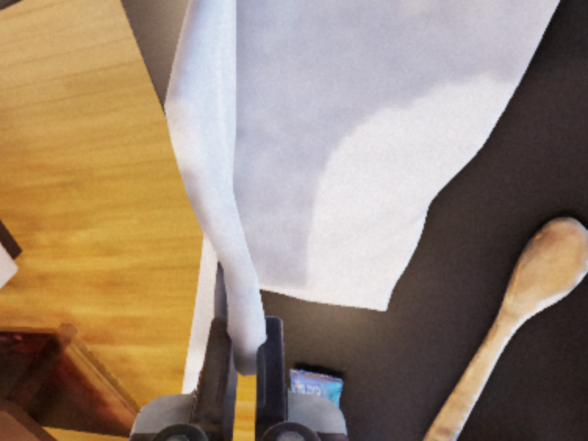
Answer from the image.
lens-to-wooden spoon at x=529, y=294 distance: 11.2 inches.
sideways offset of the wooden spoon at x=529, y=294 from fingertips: Right by 7.2 inches.
